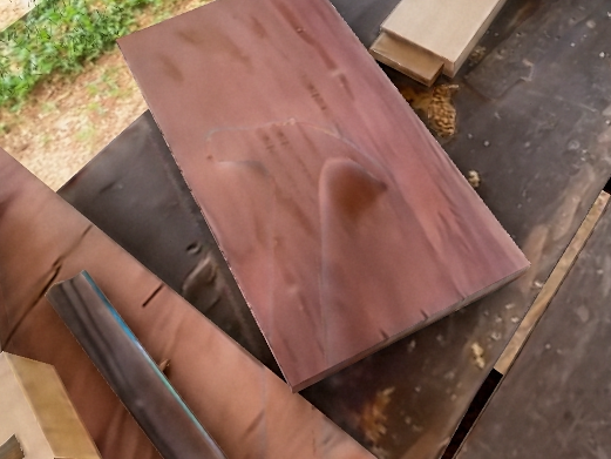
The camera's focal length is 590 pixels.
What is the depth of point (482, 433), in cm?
40.0
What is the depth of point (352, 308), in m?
0.402
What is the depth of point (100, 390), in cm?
39.5
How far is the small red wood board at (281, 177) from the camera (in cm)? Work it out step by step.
Actual span ≈ 18.9 cm
Opposite edges: (204, 217), (412, 110)
Span in the image = √((412 − 204)² + (217 − 110)²) = 234 px
Distance from the camera = focal length × actual span ÷ span in the image = 590 × 18.9 ÷ 234 = 47.7 cm
